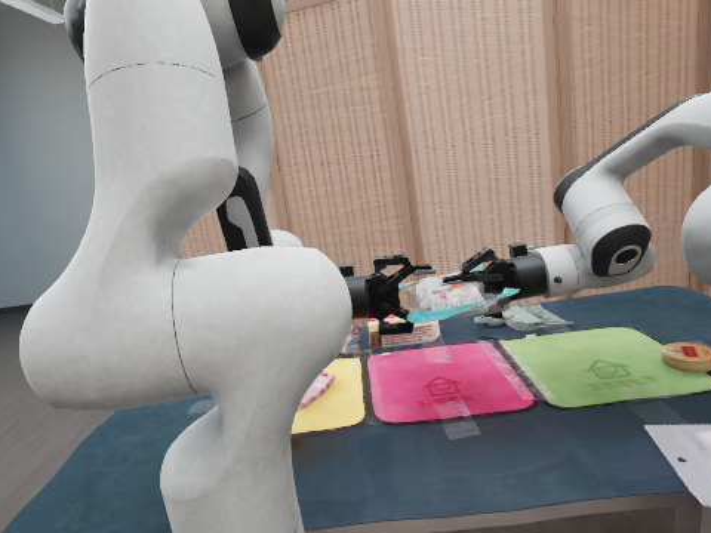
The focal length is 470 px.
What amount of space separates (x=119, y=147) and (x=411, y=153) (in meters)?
1.364

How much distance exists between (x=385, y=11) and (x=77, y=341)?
150.3 centimetres

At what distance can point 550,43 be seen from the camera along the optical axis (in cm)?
149.0

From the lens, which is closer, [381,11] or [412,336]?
[412,336]

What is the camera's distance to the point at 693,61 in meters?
1.574

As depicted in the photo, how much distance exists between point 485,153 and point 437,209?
237 millimetres

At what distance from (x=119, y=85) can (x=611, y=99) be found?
161.8 cm

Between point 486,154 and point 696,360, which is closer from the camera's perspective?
point 696,360

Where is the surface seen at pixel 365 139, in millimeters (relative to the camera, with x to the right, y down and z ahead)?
(30, -437, 1632)

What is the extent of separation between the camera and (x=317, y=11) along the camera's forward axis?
1.552 metres

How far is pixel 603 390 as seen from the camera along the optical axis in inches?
33.30

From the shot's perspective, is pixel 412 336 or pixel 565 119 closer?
pixel 412 336

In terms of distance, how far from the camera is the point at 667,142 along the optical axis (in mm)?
731

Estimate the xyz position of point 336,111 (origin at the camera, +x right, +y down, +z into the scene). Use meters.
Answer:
(-0.067, -0.534, 1.626)

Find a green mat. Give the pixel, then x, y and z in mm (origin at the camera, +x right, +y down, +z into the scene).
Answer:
(608, 364), at (477, 187, 928)

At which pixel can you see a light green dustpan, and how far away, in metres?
(532, 316), 1.171 metres

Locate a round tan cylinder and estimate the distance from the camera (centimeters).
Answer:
[696, 360], 85.4 centimeters

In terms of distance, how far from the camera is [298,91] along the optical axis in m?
1.635

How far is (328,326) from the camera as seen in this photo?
13.53 inches

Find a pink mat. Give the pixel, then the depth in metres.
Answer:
(387, 396), 0.914 metres

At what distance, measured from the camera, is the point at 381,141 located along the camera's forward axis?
5.320 ft
